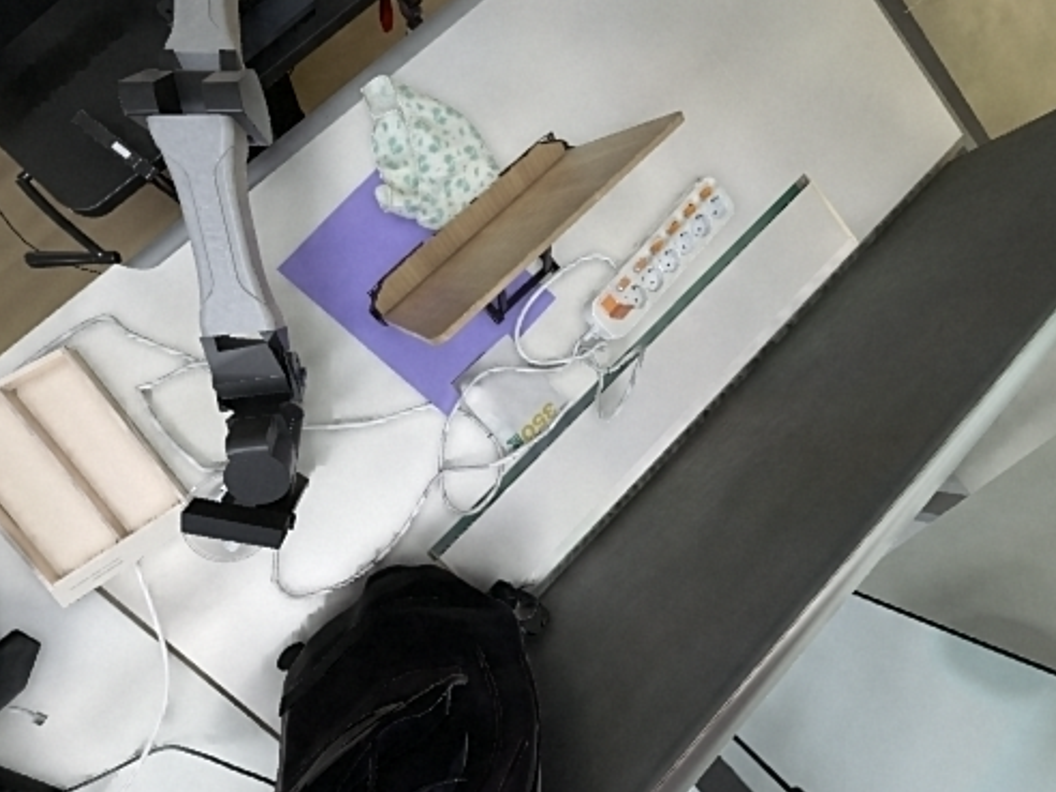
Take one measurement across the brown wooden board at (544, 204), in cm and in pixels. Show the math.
True size ≈ 40.1 cm
Edges: (405, 332), (631, 126)
Apparent size = √((631 − 405)² + (332 − 126)²) = 306 px
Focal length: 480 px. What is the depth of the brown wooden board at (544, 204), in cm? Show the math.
Distance = focal length × true size / apparent size = 480 × 40.1 / 306 = 62.9 cm
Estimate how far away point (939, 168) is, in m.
0.933
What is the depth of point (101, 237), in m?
1.275
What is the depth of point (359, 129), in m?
0.714
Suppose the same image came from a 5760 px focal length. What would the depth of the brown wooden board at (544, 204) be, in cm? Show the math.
Distance = focal length × true size / apparent size = 5760 × 40.1 / 306 = 754.8 cm
